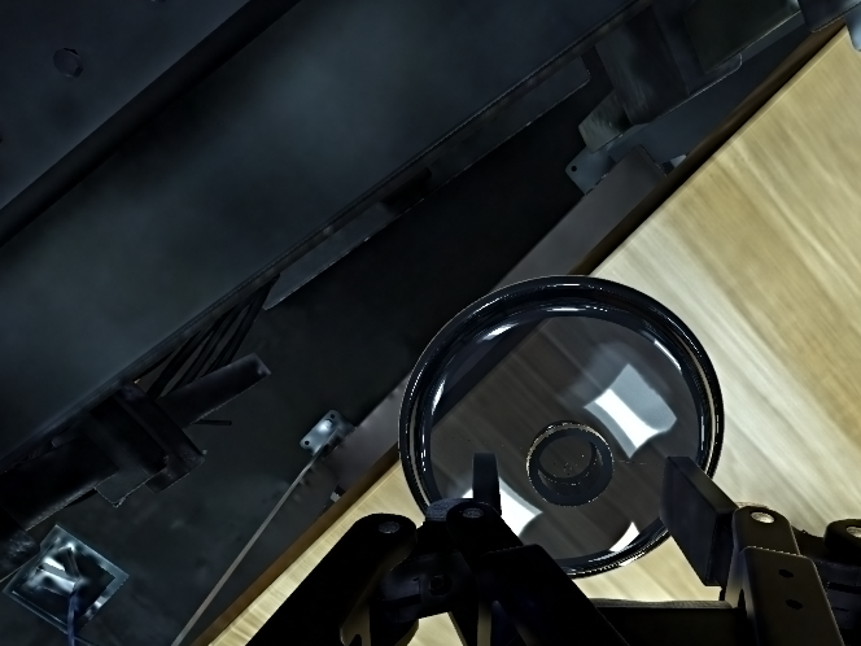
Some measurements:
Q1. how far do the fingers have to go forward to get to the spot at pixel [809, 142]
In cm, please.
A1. 3.8 cm

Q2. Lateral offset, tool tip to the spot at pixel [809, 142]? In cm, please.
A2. 7.8 cm right

